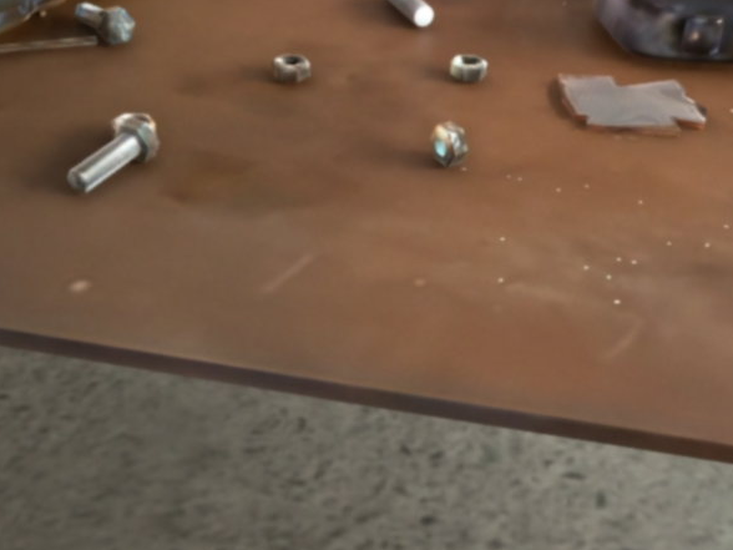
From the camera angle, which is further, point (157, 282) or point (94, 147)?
point (94, 147)

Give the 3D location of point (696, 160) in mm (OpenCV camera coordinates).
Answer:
(121, -42, 337)

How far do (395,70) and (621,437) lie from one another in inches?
8.35

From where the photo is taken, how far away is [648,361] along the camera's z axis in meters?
0.25

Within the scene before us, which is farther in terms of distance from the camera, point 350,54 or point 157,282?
point 350,54

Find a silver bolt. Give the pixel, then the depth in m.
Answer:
(130,130), 0.316 m

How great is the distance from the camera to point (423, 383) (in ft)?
0.78

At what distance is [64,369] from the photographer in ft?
4.26

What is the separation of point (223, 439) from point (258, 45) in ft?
2.82

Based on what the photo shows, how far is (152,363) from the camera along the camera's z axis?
0.815 feet

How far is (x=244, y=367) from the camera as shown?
0.796 ft

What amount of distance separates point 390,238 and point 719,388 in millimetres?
108

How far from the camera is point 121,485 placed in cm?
113.9

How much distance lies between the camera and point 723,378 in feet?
0.79

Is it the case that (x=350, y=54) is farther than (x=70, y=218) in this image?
Yes

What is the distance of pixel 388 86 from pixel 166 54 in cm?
9.2

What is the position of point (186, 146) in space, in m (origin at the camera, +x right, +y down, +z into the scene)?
(-0.061, -0.044, 0.334)

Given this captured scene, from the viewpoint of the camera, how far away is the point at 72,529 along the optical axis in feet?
3.57
